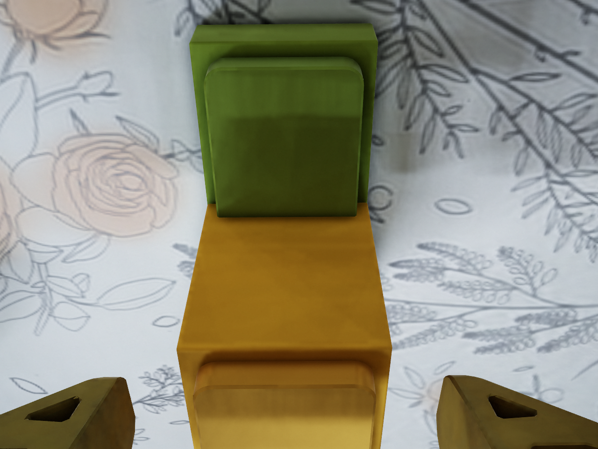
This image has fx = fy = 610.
The green toy brick at (288, 135) and pixel (300, 309) sit about 0.03 metres from each other.
The green toy brick at (288, 135) has a depth from the camera of 0.11 metres.
Going straight from pixel (286, 242) to pixel (417, 331) covers 0.06 metres.
Along the camera's viewing axis, pixel (208, 278) is 0.10 metres out.
From the camera's viewpoint, the closer of pixel (417, 331) and pixel (286, 242) is pixel (286, 242).
From the viewpoint of this photo, pixel (37, 306) is 0.15 metres away.
